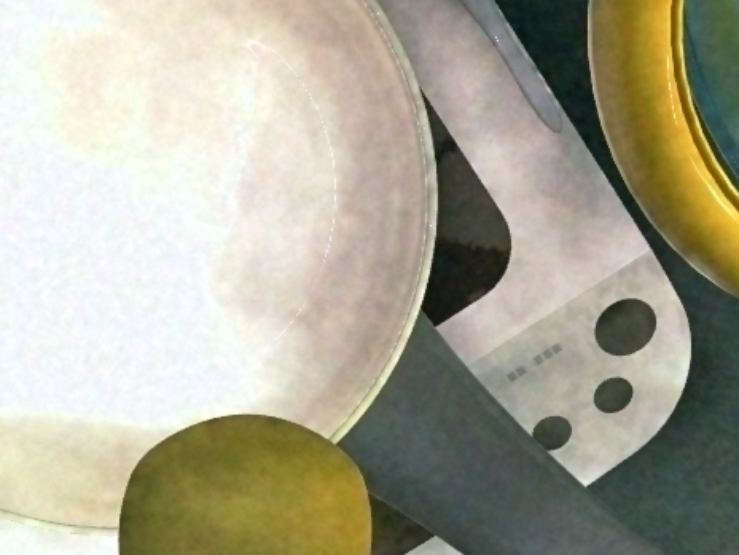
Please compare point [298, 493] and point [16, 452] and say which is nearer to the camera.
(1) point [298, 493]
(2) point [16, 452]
(1) point [298, 493]
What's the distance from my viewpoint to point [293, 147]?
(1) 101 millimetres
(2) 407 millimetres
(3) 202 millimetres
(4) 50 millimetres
(3) 202 millimetres
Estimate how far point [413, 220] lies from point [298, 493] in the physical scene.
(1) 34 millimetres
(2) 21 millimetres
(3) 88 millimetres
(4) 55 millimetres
(3) 88 millimetres
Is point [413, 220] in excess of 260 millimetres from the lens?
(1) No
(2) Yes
(1) No
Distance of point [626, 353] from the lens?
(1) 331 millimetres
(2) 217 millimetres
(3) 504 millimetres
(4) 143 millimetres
(2) 217 millimetres
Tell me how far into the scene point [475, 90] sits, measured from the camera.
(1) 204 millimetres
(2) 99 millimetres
(1) 204 millimetres
